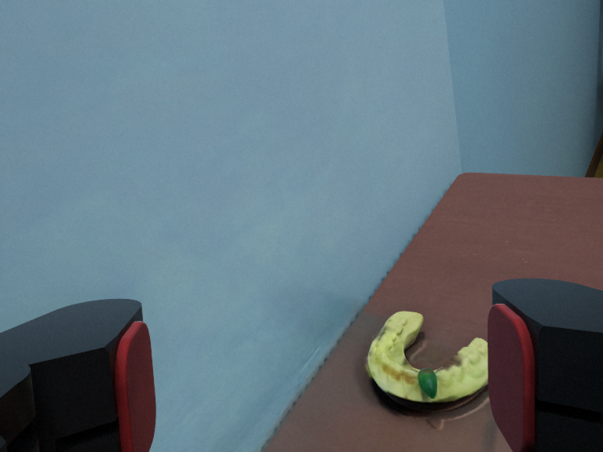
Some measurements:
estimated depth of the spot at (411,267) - 396 mm.
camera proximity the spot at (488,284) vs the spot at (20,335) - The spot at (20,335).
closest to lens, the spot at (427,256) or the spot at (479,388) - The spot at (479,388).
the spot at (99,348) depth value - 110 mm.
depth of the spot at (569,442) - 110 mm.
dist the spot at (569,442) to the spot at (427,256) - 297 mm.
